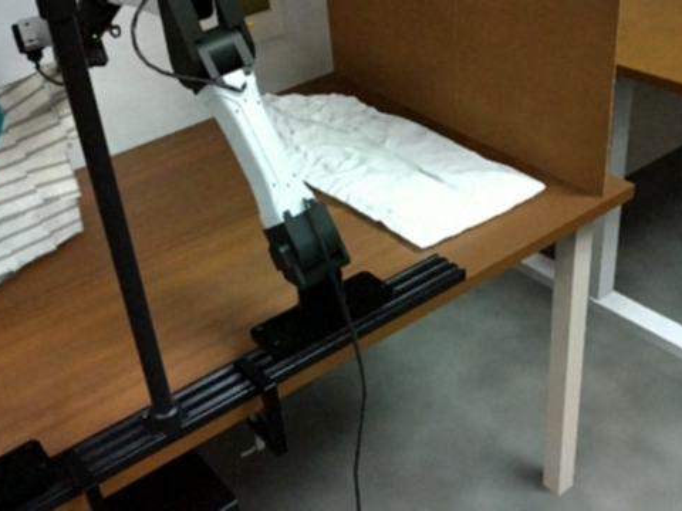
direct distance the white cloth at (401,154)–the surface at (95,491): 0.9 m
the white cloth at (401,154) range from camera: 1.6 m
the surface at (495,463) distance from viewpoint: 1.9 m
range the surface at (637,396) to the surface at (226,17): 1.4 m
depth to the surface at (175,437): 1.0 m
